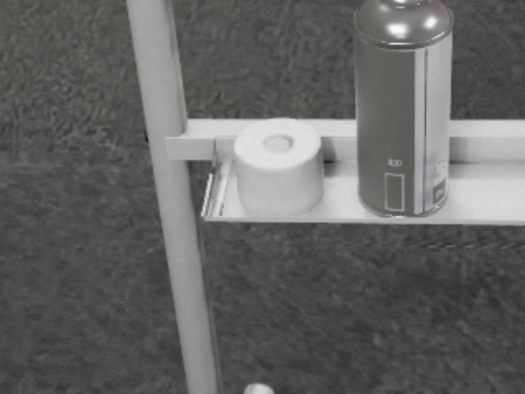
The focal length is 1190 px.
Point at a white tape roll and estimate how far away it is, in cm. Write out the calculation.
Position in the image: (272, 177)
Endpoints: (278, 118), (278, 215)
Size in pixels = 215 - 118 = 97 px
Real size ~ 7.3 cm
Depth = focal length * real size / size in pixels = 1190 * 7.3 / 97 = 89.6 cm
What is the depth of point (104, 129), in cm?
211.7
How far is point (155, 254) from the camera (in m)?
1.84
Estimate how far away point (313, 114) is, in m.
2.12
